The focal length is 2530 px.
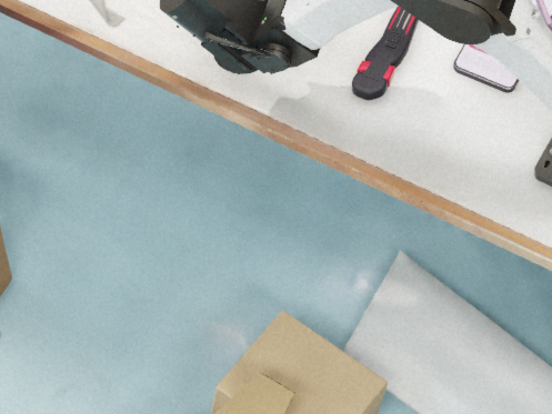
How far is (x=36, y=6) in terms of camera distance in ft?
9.544

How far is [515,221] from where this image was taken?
2757 mm

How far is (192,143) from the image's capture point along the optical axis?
3.665m

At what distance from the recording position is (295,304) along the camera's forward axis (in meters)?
3.536

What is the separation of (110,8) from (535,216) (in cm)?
54.9

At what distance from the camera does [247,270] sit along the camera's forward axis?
3564mm

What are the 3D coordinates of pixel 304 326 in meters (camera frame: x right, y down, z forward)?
(0.039, 0.161, 3.396)

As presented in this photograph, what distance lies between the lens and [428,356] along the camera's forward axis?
3.446 metres

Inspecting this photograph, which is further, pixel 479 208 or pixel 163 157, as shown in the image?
pixel 163 157

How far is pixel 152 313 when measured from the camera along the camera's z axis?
3.536 m

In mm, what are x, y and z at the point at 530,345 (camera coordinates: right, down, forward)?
(350, 191, 3496)

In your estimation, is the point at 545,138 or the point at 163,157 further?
the point at 163,157

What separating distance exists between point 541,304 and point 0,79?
864 mm

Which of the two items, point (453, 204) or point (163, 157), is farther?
point (163, 157)

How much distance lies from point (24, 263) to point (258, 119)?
84.1cm

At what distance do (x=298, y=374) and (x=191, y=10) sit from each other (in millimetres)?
810

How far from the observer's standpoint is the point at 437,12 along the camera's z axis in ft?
8.173

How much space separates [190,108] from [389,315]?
457mm

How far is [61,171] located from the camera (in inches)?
143.66

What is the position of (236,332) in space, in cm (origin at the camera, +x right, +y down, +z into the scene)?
(-5.6, 17.4, 351.8)

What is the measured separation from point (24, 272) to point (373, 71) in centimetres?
91.0
